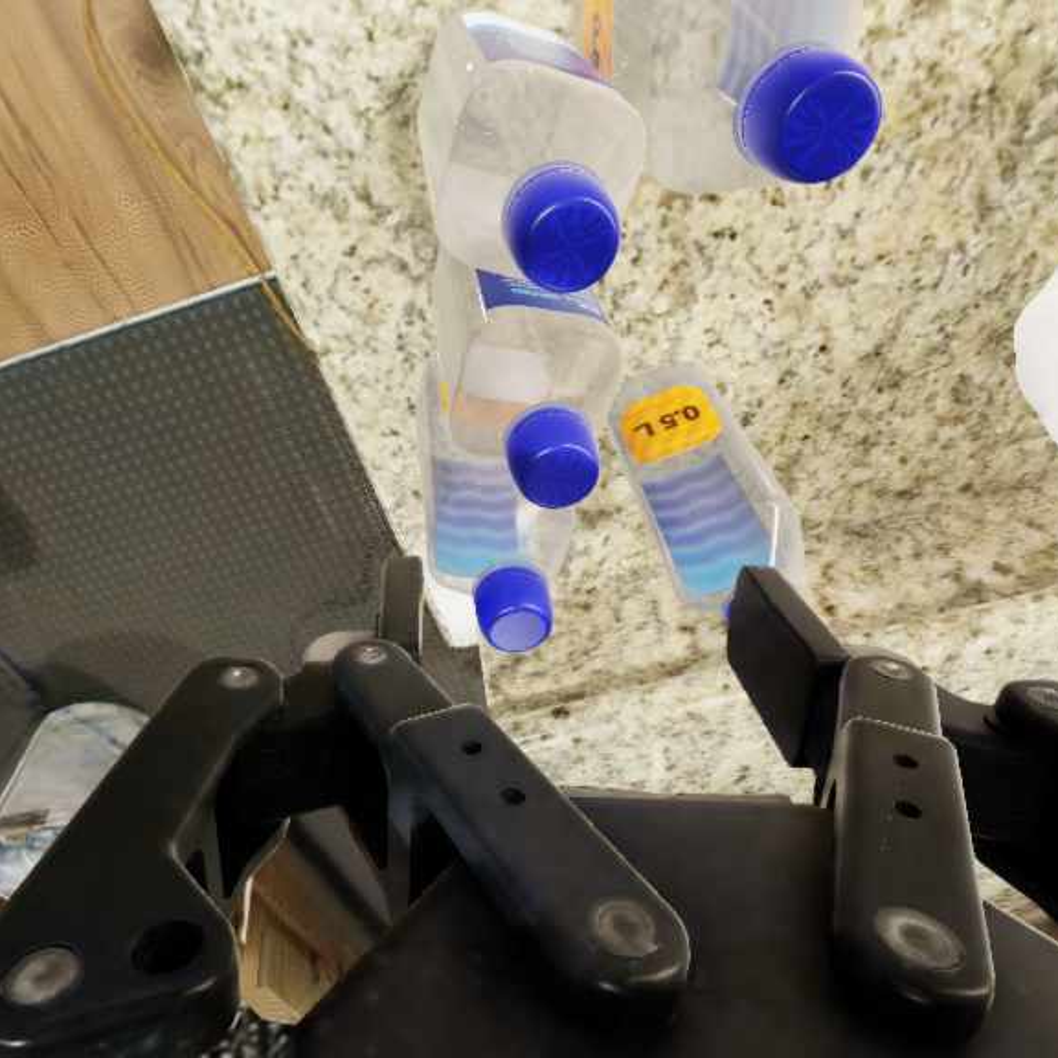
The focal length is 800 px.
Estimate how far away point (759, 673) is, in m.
0.15
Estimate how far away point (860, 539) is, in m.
0.53
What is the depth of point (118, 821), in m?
0.09
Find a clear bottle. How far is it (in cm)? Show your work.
Location: (713, 495)
Edge pixels: (641, 516), (765, 464)
Size in pixels = sqrt((765 - 641)**2 + (516 - 464)**2) = 134 px
Actual size ~ 6.1 cm
Distance = focal length * actual size / size in pixels = 800 * 6.1 / 134 = 36.4 cm
